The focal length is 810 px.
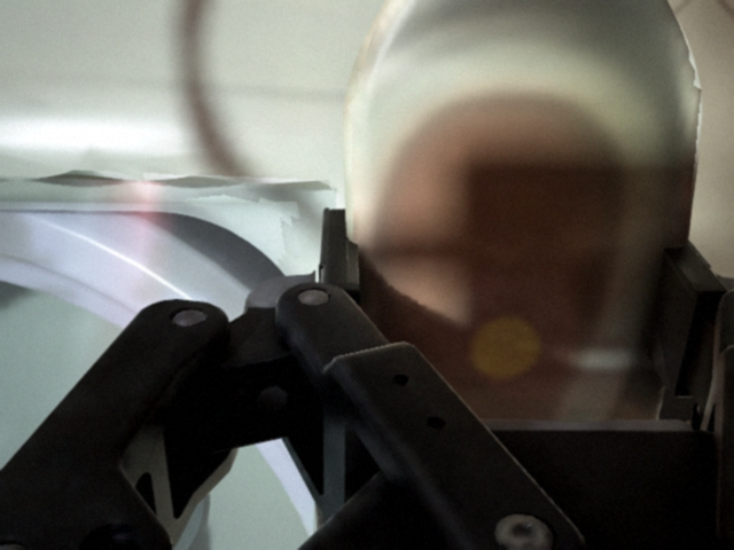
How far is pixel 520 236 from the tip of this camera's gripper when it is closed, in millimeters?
27

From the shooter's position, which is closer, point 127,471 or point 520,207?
point 127,471

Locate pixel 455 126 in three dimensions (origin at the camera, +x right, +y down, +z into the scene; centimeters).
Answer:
(1.5, -2.6, 14.0)

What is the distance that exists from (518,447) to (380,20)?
0.252ft

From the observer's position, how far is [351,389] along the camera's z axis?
0.320 feet

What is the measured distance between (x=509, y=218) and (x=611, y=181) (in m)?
0.019

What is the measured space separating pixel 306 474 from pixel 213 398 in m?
0.019

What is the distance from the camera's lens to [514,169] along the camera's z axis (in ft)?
0.467

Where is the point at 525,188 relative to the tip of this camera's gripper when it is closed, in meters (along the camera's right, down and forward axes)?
(0.002, -0.009, -0.030)

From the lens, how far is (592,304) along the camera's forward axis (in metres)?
0.151

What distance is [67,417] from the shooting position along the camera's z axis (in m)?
0.096

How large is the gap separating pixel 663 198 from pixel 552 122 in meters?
0.025

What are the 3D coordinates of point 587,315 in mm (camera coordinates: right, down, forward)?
(42, 8, 152)

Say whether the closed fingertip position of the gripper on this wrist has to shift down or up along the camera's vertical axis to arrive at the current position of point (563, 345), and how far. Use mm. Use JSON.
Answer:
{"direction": "down", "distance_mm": 20}

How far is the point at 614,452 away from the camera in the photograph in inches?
3.81

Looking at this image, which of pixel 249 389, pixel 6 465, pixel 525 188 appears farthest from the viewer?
pixel 525 188

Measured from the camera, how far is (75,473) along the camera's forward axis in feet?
0.287

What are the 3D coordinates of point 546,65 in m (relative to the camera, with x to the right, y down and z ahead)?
(0.031, -0.036, 0.137)

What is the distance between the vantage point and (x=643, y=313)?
15.2 cm

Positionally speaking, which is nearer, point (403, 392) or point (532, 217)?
point (403, 392)

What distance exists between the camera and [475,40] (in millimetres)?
136

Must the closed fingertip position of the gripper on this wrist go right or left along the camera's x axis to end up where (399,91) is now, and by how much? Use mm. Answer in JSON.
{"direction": "left", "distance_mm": 20}

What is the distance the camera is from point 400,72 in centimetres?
13.7

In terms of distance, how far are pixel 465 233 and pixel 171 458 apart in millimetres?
64

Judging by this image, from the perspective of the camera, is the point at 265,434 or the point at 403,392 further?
the point at 265,434

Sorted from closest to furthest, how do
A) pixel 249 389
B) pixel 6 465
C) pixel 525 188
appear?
pixel 6 465 < pixel 249 389 < pixel 525 188

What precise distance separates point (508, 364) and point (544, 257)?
23 mm
